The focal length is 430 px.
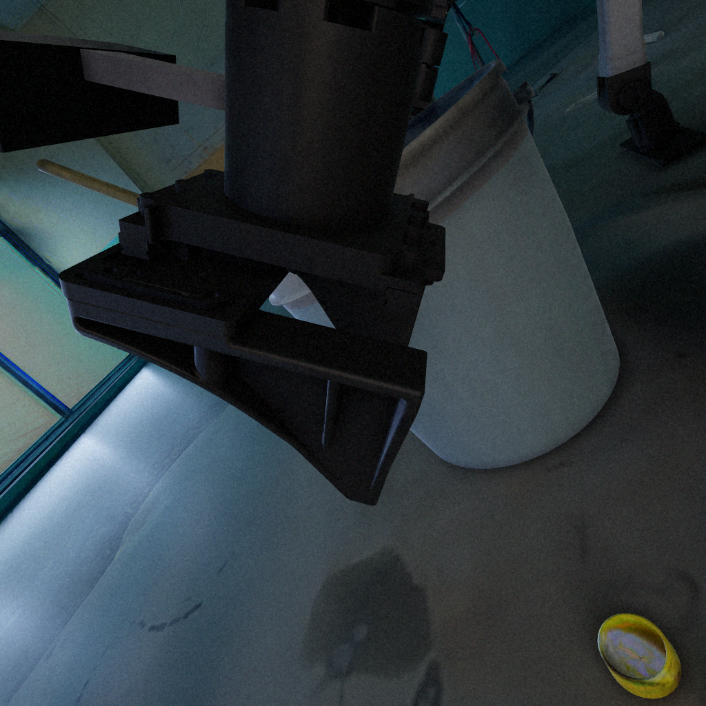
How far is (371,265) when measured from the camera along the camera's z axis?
120mm

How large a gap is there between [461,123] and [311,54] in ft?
0.721

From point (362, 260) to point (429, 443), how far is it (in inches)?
14.90

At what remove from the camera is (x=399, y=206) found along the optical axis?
163 mm

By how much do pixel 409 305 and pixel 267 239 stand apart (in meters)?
0.045

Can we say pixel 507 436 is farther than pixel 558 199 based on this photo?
Yes

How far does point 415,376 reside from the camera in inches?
4.48

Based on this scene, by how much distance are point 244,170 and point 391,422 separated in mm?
89

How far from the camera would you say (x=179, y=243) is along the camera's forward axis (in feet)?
0.439

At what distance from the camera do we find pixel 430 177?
0.288 m

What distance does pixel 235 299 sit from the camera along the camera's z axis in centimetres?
12.2

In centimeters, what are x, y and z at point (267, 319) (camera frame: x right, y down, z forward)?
(-2.5, -1.0, 12.5)

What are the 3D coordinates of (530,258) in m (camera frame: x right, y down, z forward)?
(0.138, -0.073, 0.331)

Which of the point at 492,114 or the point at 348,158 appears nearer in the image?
the point at 348,158

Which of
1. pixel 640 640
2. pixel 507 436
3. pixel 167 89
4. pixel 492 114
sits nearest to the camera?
pixel 167 89

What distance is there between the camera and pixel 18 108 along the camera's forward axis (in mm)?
114

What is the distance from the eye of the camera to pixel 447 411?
15.46 inches
